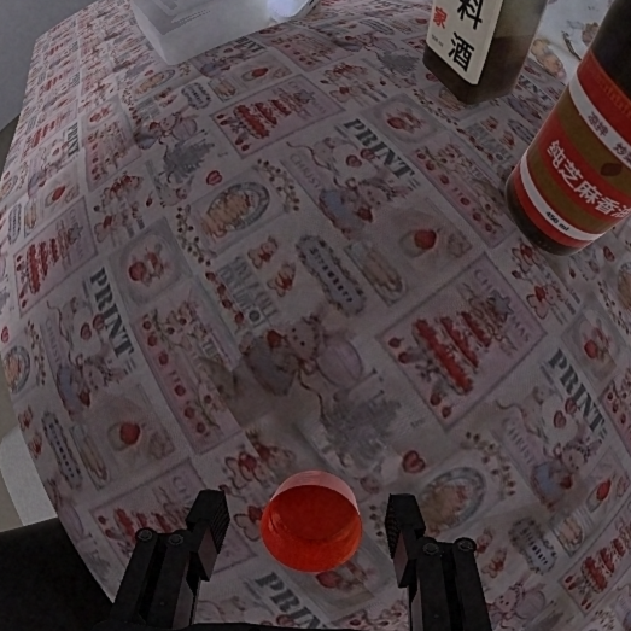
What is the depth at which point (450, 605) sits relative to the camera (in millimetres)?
67

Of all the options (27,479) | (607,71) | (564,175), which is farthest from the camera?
(27,479)

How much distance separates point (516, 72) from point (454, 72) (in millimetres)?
53

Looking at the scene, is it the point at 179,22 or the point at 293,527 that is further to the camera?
the point at 179,22

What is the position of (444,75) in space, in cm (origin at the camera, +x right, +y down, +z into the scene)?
(9.2, -16.9, 18.1)

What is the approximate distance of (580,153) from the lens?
0.09 meters

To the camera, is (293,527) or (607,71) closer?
(607,71)

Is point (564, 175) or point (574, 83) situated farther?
point (564, 175)

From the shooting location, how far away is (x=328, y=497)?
0.13 metres

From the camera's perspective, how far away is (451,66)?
6.63 inches

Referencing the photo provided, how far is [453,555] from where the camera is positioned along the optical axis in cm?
7.3

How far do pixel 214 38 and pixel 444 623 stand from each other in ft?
1.26

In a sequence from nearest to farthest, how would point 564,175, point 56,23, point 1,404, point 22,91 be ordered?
point 564,175 → point 1,404 → point 56,23 → point 22,91

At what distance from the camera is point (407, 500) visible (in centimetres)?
9.8

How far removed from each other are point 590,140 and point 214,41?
307mm

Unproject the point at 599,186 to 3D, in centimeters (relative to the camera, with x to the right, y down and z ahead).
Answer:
(11.6, -4.9, 9.4)

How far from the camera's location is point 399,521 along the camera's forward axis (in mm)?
89

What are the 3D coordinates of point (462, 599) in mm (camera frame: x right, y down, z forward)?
(35, 74, 58)

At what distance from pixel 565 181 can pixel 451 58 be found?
12.9 cm

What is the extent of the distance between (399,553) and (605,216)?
0.516ft

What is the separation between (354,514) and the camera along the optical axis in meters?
0.13

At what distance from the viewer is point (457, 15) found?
13.1 cm

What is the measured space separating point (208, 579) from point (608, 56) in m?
0.22
